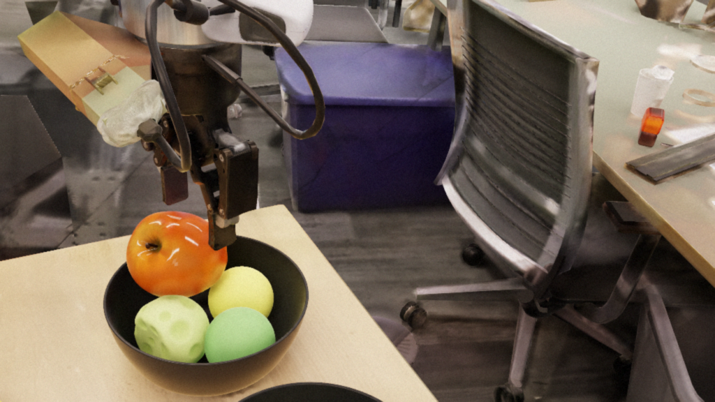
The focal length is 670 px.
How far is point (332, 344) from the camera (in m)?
0.63
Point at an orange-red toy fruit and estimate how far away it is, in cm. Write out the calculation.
Position in the image: (170, 239)
Edges: (126, 254), (226, 254)
Size in pixels = 226 - 126 = 100 px
Real size: about 8.5 cm
Depth = focal length * real size / size in pixels = 670 * 8.5 / 100 = 57.0 cm
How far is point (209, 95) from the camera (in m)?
0.47
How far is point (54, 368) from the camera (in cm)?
57.4
